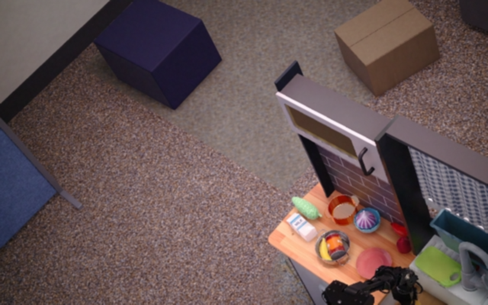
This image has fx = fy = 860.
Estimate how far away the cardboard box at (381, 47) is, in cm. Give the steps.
Actual size: about 36.8 cm
Edge pixels: (349, 67), (427, 19)
Size in the image = sqrt((427 - 349)^2 + (67 - 19)^2) = 92 px
Depth = focal length * actual size / size in the image = 860 * 36.8 / 92 = 344.0 cm
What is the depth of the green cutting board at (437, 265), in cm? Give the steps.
Actual size: about 12.8 cm
Edge pixels: (420, 254), (460, 280)
Size in the image = sqrt((460 - 420)^2 + (280 - 254)^2) = 48 px
Depth = focal length * actual size / size in the image = 860 * 12.8 / 48 = 229.3 cm
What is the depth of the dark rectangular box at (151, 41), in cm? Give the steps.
Actual size: about 46.9 cm
Edge pixels: (121, 13), (198, 85)
Size in the image = sqrt((198 - 121)^2 + (85 - 13)^2) = 105 px
Depth = focal length * actual size / size in the image = 860 * 46.9 / 105 = 384.1 cm
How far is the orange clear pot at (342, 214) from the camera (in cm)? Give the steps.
Actual size: about 8.7 cm
Edge pixels: (335, 223), (349, 196)
Size in the image = sqrt((349 - 335)^2 + (223 - 196)^2) = 30 px
Depth = focal length * actual size / size in the image = 860 * 8.7 / 30 = 249.4 cm
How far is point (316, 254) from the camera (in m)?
2.391
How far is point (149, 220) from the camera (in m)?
3.353
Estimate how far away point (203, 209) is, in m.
3.298
